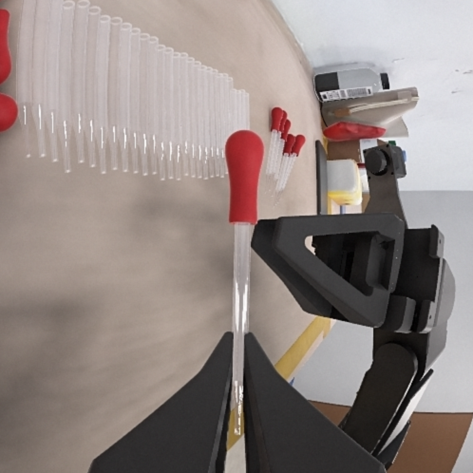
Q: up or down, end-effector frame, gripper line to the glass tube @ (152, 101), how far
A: 96mm up in the wrist view.
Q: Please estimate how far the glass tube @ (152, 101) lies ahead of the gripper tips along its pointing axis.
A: Still 93mm.
